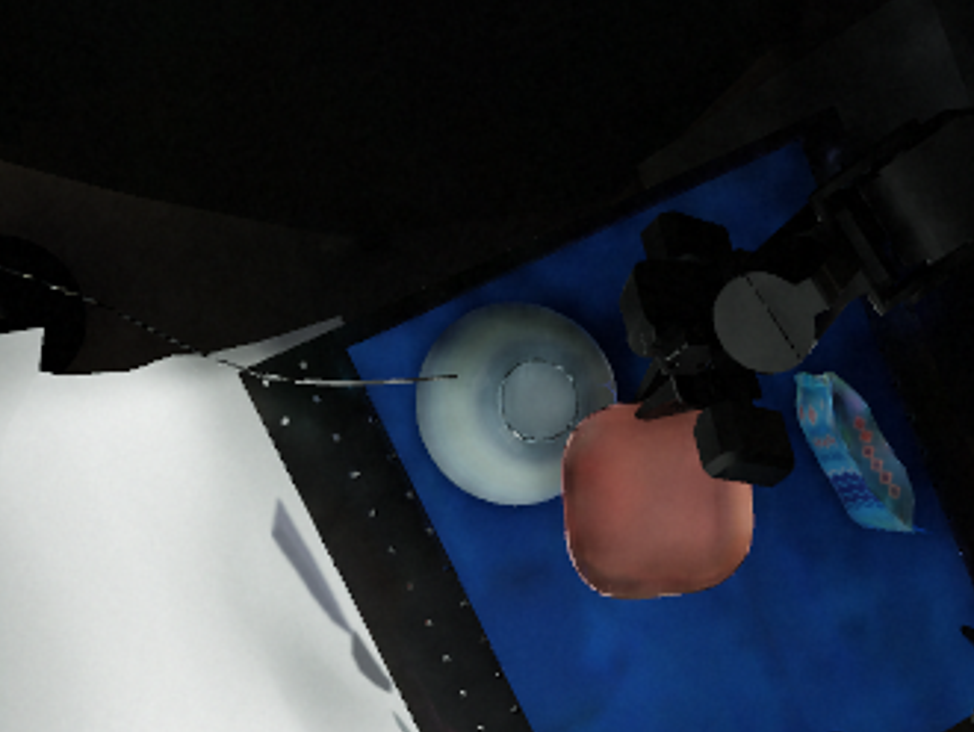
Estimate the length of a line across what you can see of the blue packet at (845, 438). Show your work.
Physical span ≈ 13.7 cm
Edges: (808, 375), (900, 531)
Span in the image = √((900 − 808)² + (531 − 375)²) = 181 px
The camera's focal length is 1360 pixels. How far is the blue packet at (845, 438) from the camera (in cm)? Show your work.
Depth = focal length × physical span / span in the image = 1360 × 13.7 / 181 = 102.9 cm
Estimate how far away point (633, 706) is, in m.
1.047
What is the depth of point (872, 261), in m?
0.734
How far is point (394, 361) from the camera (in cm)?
97.0
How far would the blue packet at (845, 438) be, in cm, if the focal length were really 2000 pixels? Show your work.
Depth = focal length × physical span / span in the image = 2000 × 13.7 / 181 = 151.4 cm
